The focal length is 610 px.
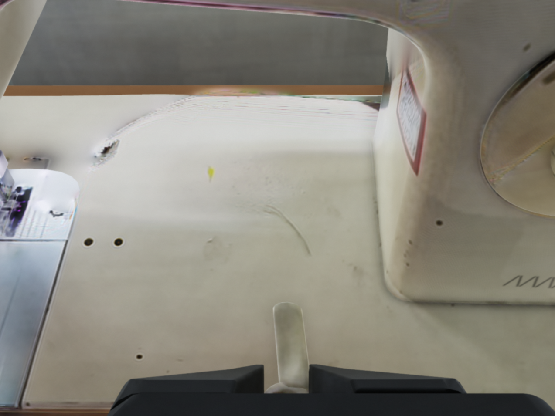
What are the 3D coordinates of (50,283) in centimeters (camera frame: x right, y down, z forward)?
(-9.7, 3.2, 25.9)

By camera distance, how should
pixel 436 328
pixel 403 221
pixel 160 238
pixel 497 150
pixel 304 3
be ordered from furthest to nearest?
pixel 160 238 > pixel 436 328 > pixel 403 221 > pixel 497 150 > pixel 304 3

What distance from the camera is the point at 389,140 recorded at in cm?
25.4

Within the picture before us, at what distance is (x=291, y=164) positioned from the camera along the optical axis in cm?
30.2

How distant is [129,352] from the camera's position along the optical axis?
238 millimetres

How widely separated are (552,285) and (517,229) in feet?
0.139

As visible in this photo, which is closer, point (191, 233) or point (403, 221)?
point (403, 221)

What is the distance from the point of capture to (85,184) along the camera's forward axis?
0.296 meters

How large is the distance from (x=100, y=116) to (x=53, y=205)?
0.209 feet

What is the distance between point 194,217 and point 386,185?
0.089 metres

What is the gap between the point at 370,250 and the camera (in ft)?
0.877

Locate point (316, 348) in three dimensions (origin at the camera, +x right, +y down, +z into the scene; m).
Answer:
(0.015, 0.055, 0.238)

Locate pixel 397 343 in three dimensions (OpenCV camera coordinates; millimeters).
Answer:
(47, 53, 239)

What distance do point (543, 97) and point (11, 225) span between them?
23.0 centimetres

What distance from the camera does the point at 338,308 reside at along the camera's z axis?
0.249 metres

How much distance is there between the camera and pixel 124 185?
29.5cm

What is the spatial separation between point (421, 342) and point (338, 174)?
9.4 cm

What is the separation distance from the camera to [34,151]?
311 millimetres

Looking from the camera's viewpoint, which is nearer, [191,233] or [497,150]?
[497,150]

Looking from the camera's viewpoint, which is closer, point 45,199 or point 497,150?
point 497,150

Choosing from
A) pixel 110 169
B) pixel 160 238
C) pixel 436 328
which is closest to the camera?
pixel 436 328

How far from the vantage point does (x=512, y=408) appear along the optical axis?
0.301 feet

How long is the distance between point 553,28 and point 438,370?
0.134 meters
